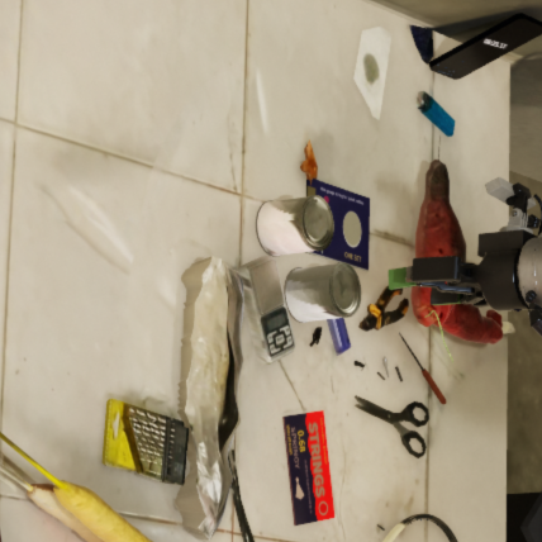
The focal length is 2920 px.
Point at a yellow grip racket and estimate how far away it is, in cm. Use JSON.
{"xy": [98, 516], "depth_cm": 308.0}
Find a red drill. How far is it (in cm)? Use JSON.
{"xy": [437, 210], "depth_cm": 368.7}
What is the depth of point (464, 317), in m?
3.722
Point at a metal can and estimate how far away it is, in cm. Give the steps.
Location: (310, 299)
Edges: (319, 266), (325, 318)
Size in pixels = √((325 - 319)² + (318 - 266)²) = 52 px
True size ≈ 6.3 cm
Distance = focal length × true size / size in pixels = 2920 × 6.3 / 52 = 353.8 cm
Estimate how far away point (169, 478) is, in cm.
324.3
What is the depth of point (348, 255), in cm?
359.0
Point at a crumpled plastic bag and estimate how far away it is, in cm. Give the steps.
Location: (207, 310)
Edges: (204, 538), (214, 257)
Size in pixels = √((214 - 204)² + (538 - 257)²) = 281 px
True size ≈ 31.8 cm
Distance = focal length × true size / size in pixels = 2920 × 31.8 / 281 = 330.4 cm
